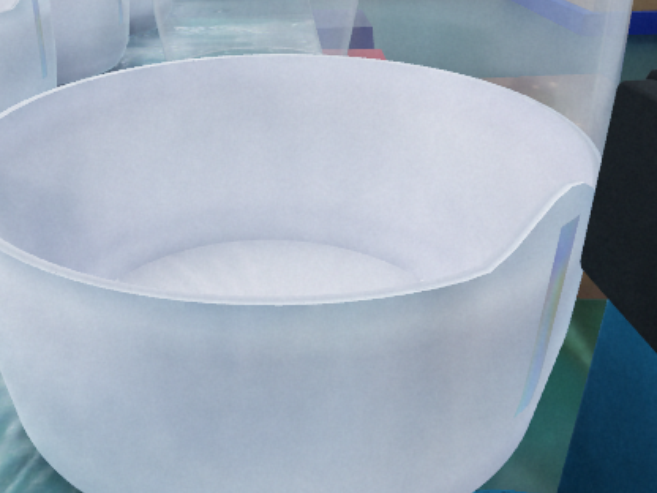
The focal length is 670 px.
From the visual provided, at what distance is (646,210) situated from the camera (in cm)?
6.9

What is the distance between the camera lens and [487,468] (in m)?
0.158

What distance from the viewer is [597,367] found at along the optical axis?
0.387 metres

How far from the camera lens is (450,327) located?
121mm

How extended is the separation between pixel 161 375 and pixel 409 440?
1.91 inches

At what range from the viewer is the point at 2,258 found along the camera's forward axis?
118mm

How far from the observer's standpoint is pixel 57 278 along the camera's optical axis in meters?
0.112

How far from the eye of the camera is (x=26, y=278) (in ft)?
0.382

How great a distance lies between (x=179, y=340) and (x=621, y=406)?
1.016 ft

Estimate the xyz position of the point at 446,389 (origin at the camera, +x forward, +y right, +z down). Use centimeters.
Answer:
(12.9, 2.0, 2.6)

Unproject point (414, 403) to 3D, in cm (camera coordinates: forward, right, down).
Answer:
(12.7, 1.4, 2.8)

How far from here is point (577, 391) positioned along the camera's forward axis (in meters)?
1.340

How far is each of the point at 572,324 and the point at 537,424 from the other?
33.3 centimetres

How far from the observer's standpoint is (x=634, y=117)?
7.0 centimetres

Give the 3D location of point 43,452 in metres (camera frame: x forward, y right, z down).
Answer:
(0.154, -0.069, 0.049)
